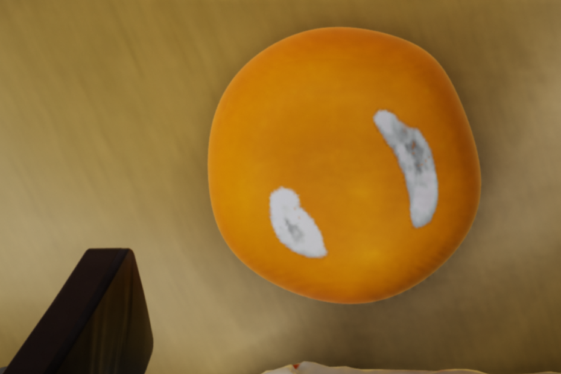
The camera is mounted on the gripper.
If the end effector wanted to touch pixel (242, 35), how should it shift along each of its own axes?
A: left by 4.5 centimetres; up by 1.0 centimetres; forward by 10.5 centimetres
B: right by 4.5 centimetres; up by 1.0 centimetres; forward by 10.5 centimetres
A
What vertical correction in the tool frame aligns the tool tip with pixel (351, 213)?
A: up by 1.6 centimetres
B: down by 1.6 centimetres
B
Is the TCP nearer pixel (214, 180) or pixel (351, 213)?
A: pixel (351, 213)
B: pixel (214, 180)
A
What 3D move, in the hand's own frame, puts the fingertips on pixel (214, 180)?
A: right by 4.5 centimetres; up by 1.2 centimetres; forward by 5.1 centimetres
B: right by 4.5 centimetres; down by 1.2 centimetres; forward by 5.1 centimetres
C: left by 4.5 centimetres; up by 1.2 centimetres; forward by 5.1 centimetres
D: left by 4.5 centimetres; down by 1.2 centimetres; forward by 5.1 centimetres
D
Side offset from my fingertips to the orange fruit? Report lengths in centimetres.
left by 0.9 centimetres
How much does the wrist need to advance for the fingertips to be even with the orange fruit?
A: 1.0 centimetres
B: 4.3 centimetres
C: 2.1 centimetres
B
